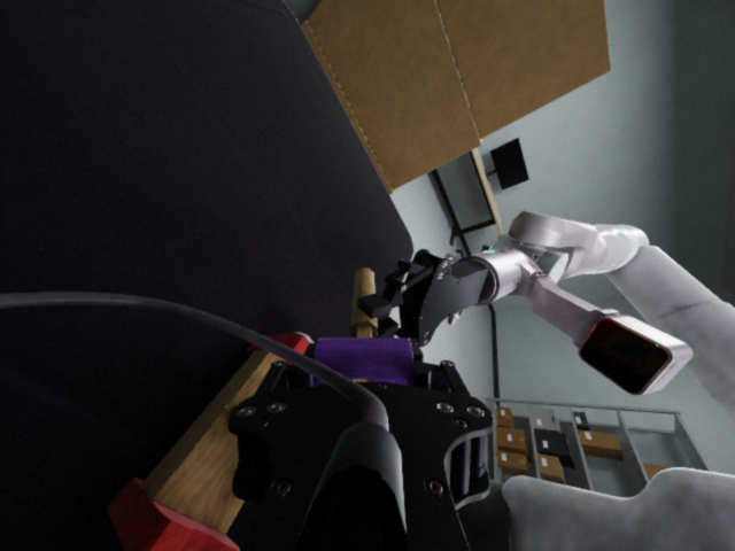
The distance separating the surface at column 334, row 72 and the surface at column 485, row 105 is roughly 650 millimetres.
In camera coordinates, the surface at column 157, row 82 has a depth of 242 millimetres.
The camera's distance to the surface at column 334, row 72 comes out to 1023 millimetres.
The surface at column 485, row 105 is at a depth of 917 millimetres.
For the surface at column 320, row 201 versus the surface at column 117, row 312, closer to the camera is the surface at column 117, row 312.
